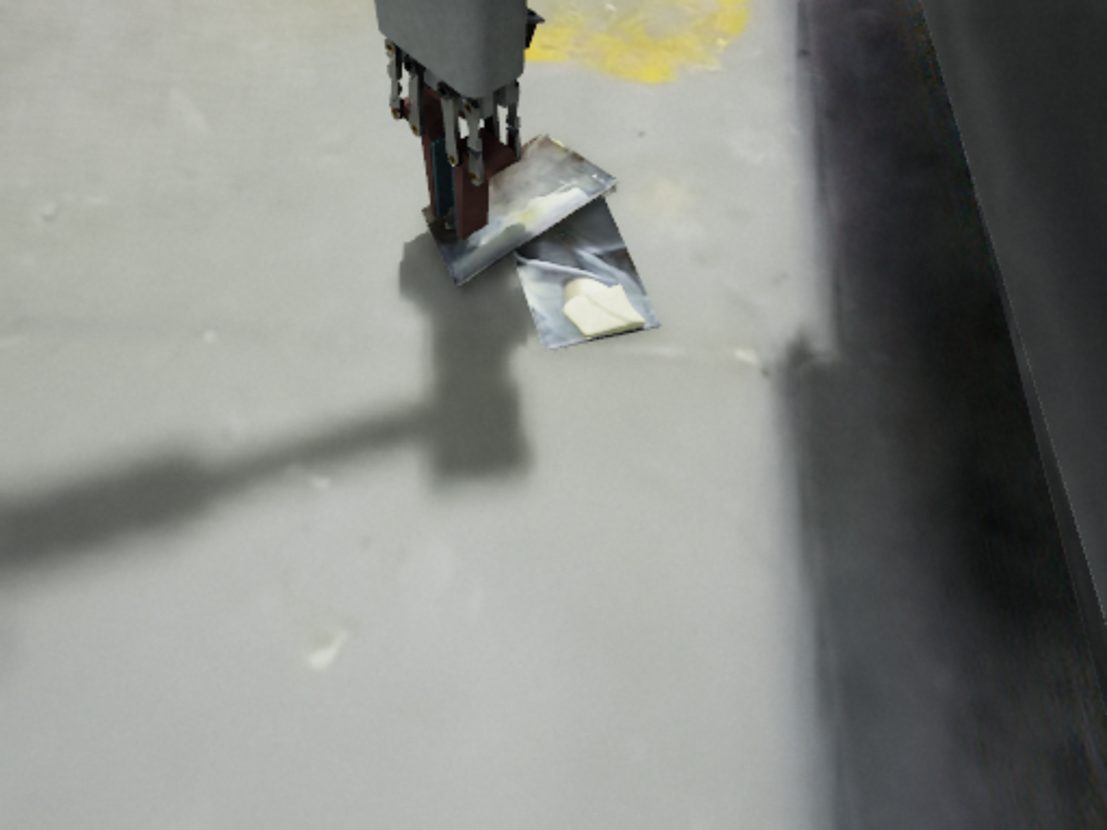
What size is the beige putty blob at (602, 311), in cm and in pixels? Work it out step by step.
Real span ≈ 3.9 cm
Opposite edges: (568, 320), (631, 305)
Apparent span = √((631 − 568)² + (320 − 305)²) = 65 px
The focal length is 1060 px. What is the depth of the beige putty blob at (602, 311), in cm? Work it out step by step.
Depth = focal length × real span / apparent span = 1060 × 3.9 / 65 = 63.6 cm
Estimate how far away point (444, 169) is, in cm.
62.7
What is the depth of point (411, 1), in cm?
51.6
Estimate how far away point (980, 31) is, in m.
0.32
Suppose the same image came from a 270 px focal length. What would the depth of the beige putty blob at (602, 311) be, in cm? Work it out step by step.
Depth = focal length × real span / apparent span = 270 × 3.9 / 65 = 16.2 cm
